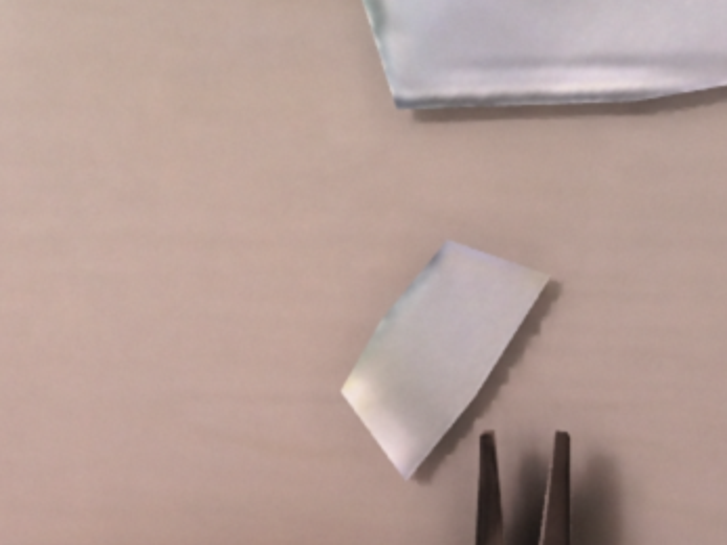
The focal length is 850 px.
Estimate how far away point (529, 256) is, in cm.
13.7
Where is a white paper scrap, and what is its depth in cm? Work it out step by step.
Location: (407, 413)
Endpoints: (375, 437), (496, 256)
Span in the image = sqrt((496 - 375)^2 + (437 - 256)^2) = 218 px
Physical span: about 3.5 cm
Depth = focal length * physical span / span in the image = 850 * 3.5 / 218 = 13.6 cm
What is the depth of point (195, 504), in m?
0.143
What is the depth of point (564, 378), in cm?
13.9
